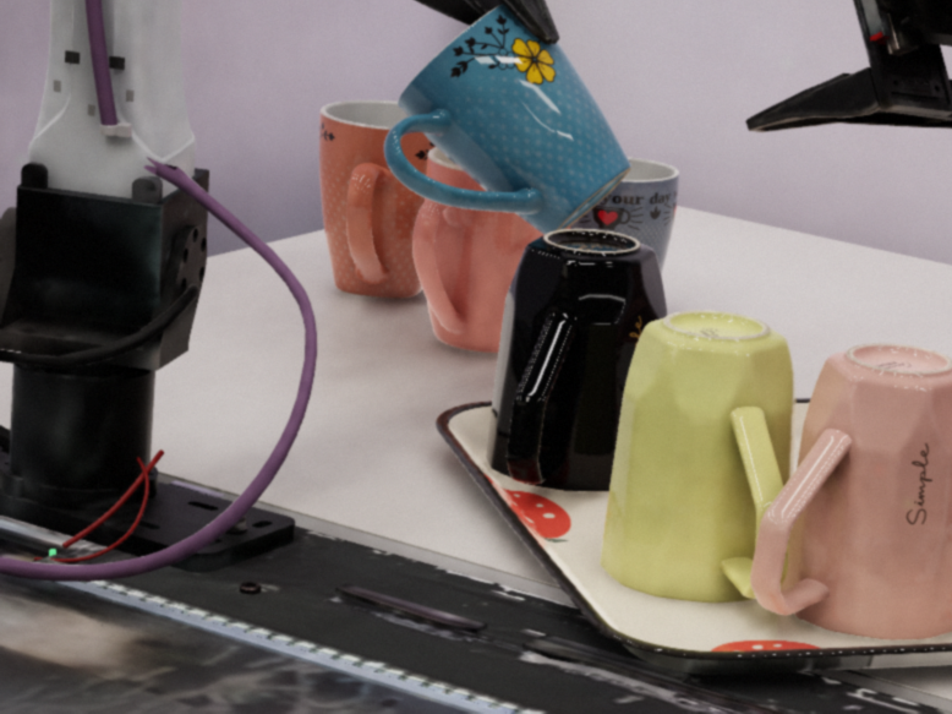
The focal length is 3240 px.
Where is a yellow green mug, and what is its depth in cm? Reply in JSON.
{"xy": [716, 420], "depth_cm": 138.7}
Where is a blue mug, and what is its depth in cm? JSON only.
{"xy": [501, 124], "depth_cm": 162.6}
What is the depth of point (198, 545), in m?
1.312
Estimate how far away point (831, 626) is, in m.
1.378
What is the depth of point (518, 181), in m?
1.634
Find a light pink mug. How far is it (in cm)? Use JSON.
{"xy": [858, 474], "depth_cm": 136.6}
